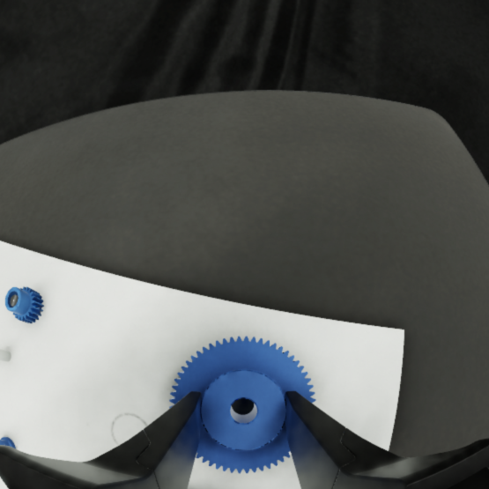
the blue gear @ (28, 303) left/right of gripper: Left
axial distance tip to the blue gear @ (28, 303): 3.2 cm
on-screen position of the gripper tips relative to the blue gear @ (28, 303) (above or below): Below
